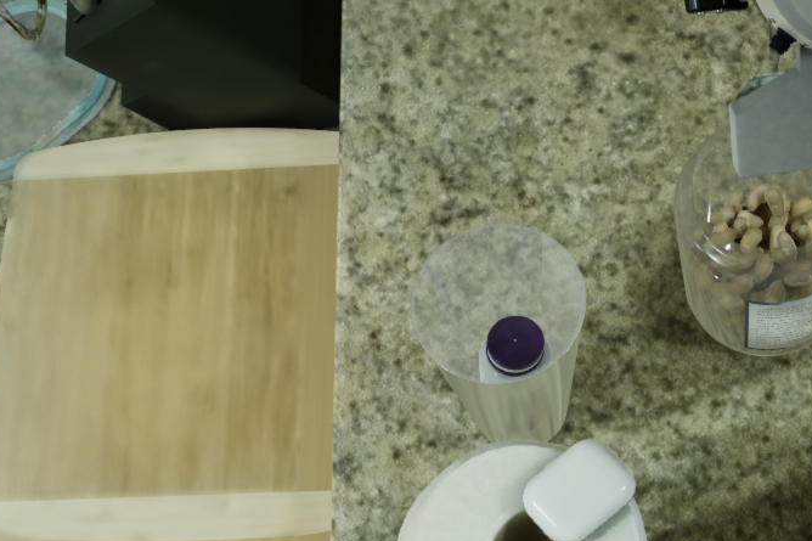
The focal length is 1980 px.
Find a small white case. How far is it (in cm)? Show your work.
Location: (567, 508)
Edges: (537, 526), (619, 457)
Span in the image = sqrt((619 - 537)**2 + (526 - 457)**2) = 107 px
Real span ~ 6.0 cm
Distance from the camera = focal length * real span / span in the image = 1980 * 6.0 / 107 = 111.0 cm
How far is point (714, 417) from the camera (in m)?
1.412
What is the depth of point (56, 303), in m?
1.617
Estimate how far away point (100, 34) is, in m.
1.536
